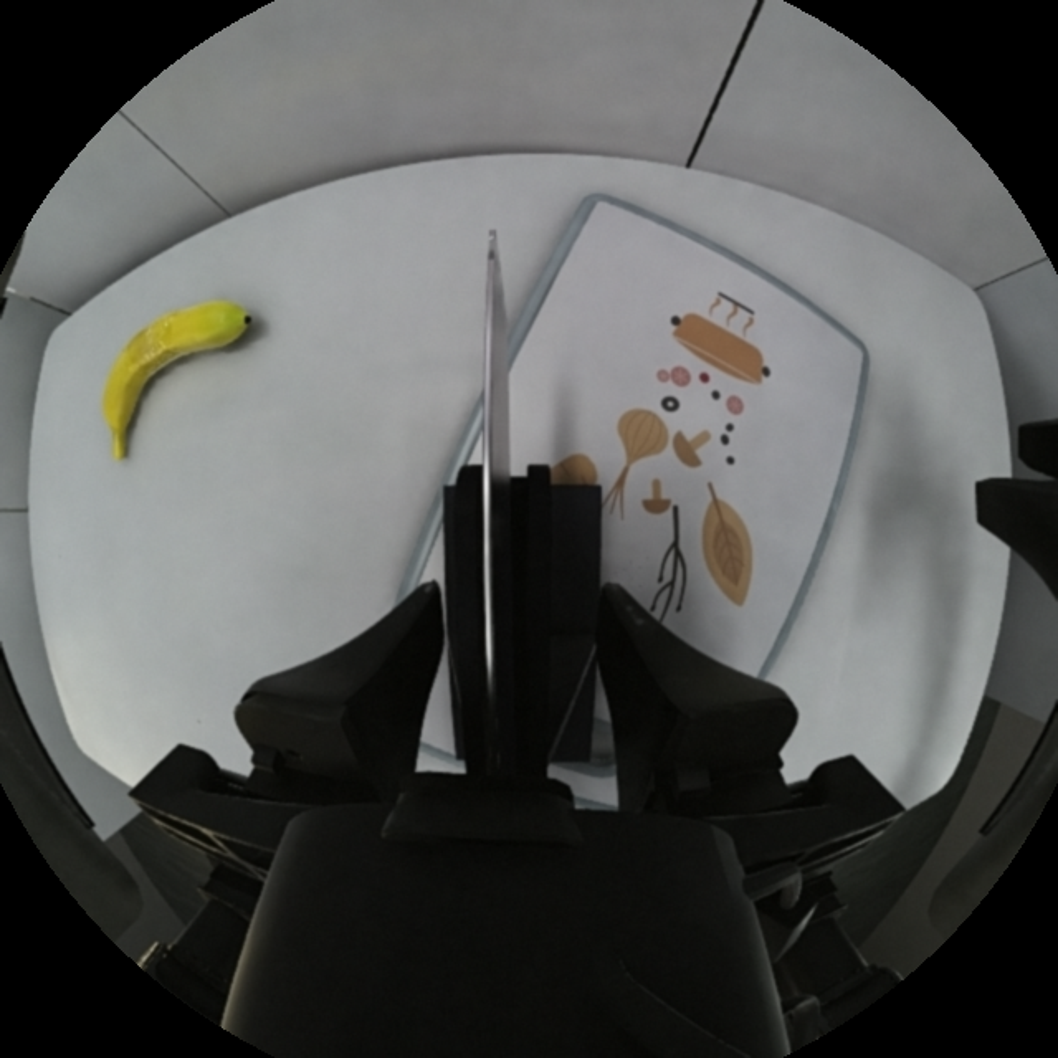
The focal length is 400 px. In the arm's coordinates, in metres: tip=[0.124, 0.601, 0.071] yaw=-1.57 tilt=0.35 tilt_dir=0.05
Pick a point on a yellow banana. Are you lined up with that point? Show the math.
Yellow banana: pixel (190, 328)
Going straight down, the gripper lands at: (519, 601)
Offset right in the picture ≈ -0.225 m
Offset up in the picture ≈ 0.155 m
Picture right, in the arm's axes = (cos(yaw), sin(yaw)) = (cos(-1.57), sin(-1.57)) = (0.001, -1.000)
Picture up, in the arm's axes = (-sin(yaw), cos(yaw)) = (1.000, 0.001)
Move = offset right * picture right + offset up * picture up = -0.225 * (0.001, -1.000) + 0.155 * (1.000, 0.001) = (0.155, 0.225) m
Target = tip + move = (0.124, 0.601) + (0.155, 0.225) = (0.279, 0.826) m
Length of the move = sqrt(0.155^2 + 0.225^2) = 0.273 m
Lined up (within 0.02 m)? 0.273 >= 0.02, so no
